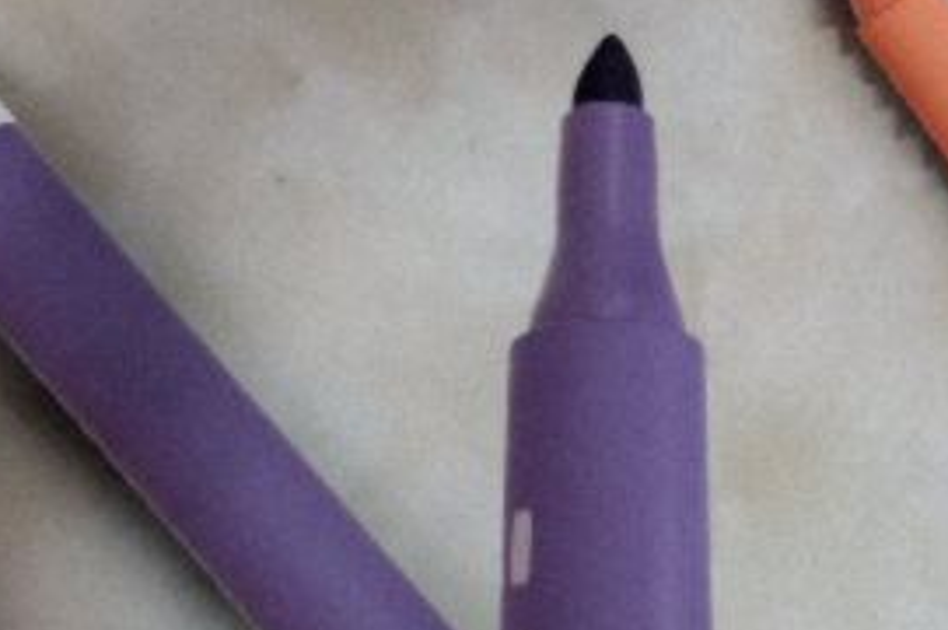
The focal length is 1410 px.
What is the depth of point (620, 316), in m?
0.102
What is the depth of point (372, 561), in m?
0.147
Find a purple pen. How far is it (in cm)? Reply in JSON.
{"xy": [201, 425], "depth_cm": 14.3}
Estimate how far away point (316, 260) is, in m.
0.172
